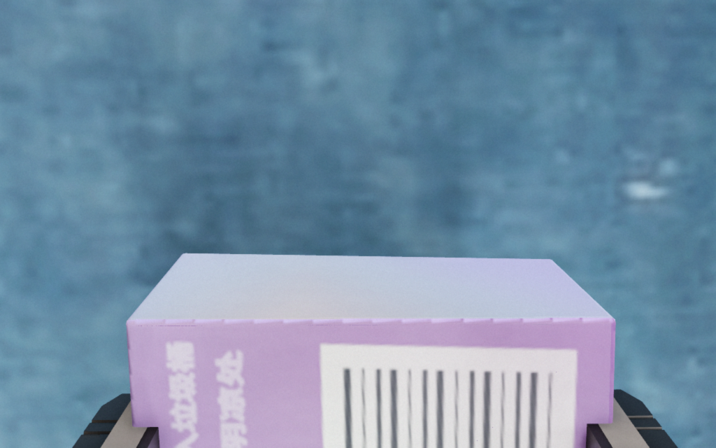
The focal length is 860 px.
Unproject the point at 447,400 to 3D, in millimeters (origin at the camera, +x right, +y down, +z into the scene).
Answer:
(13, 26, 125)

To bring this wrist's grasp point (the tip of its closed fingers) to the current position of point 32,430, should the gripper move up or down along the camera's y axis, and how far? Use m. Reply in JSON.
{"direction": "down", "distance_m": 0.021}

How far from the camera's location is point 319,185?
0.213 m

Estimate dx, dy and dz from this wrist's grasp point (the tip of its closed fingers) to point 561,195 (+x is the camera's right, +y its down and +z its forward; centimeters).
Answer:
(4.8, -4.1, 5.8)

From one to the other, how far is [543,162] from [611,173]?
17 mm

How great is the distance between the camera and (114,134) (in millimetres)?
211

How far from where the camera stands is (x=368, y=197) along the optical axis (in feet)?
0.699

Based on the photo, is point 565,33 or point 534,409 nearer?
point 534,409

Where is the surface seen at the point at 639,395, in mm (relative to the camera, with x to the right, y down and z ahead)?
(73, 45, 223)

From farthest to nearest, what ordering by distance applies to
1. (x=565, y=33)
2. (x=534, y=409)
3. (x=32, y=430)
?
(x=32, y=430) → (x=565, y=33) → (x=534, y=409)

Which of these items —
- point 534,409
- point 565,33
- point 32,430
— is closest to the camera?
point 534,409

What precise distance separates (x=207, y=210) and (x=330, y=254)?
0.033 m

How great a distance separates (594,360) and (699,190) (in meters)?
0.104

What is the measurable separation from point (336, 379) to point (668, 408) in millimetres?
133

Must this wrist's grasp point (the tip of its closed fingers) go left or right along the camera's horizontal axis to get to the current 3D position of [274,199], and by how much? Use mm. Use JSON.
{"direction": "left", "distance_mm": 23}

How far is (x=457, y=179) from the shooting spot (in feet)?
0.693

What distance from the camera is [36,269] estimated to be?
21.9 cm

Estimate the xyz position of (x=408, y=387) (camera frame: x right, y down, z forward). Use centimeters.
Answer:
(0.7, 2.4, 12.4)

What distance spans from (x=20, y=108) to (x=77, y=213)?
0.029 metres

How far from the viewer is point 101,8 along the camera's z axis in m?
0.204

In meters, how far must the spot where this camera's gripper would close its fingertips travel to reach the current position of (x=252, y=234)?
0.076

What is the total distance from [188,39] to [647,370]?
14.2 cm

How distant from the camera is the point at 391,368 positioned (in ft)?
0.405

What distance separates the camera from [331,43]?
205 millimetres

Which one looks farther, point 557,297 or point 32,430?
point 32,430

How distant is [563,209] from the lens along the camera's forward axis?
0.212 m
